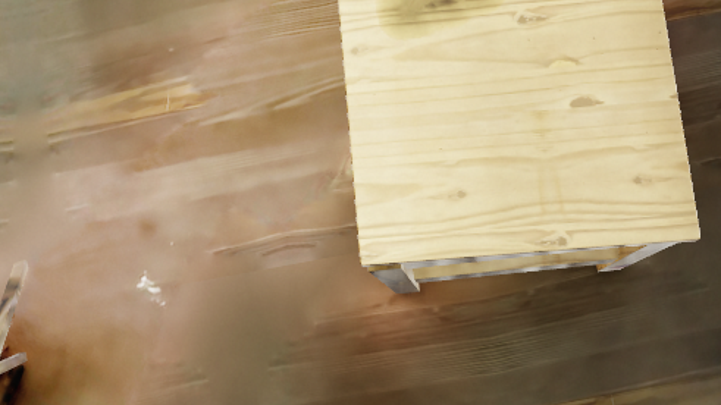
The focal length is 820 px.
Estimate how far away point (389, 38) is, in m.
0.989
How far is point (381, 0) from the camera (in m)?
0.999
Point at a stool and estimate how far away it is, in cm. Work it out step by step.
Pixel: (508, 169)
Edges: (348, 126), (678, 98)
Size in pixels = √((678 - 348)² + (126 - 98)²) = 331 px
True size ≈ 39.1 cm
Depth = focal length · true size / size in pixels = 820 · 39.1 / 331 = 96.9 cm
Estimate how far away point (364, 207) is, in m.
0.952
